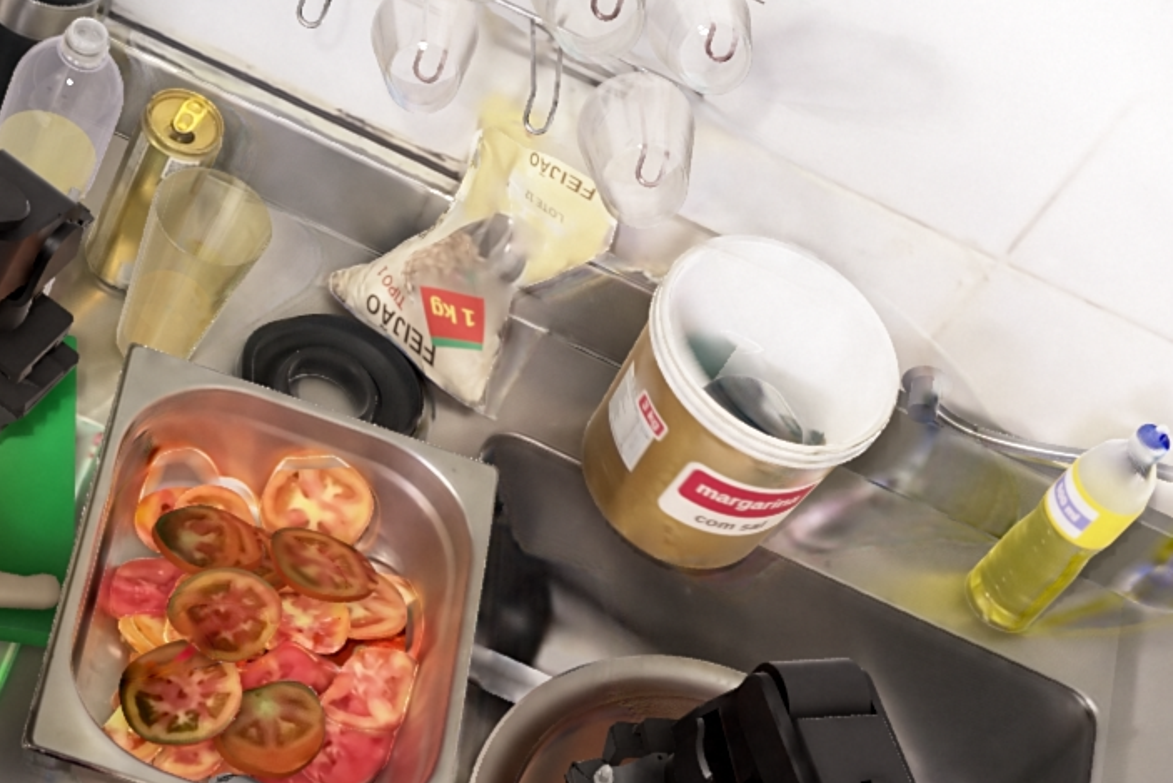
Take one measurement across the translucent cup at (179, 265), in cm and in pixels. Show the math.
Physical size ≈ 7.2 cm
Opposite edges: (138, 254), (241, 282)
Size in the image = √((241 - 138)² + (282 - 254)²) = 107 px
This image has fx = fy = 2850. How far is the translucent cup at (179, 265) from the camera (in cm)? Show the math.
Distance = focal length × physical size / size in the image = 2850 × 7.2 / 107 = 191.8 cm
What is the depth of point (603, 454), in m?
2.041
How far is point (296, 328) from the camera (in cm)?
203.7
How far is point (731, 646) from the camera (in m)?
2.177
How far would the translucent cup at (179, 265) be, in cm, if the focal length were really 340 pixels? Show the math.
Distance = focal length × physical size / size in the image = 340 × 7.2 / 107 = 22.9 cm
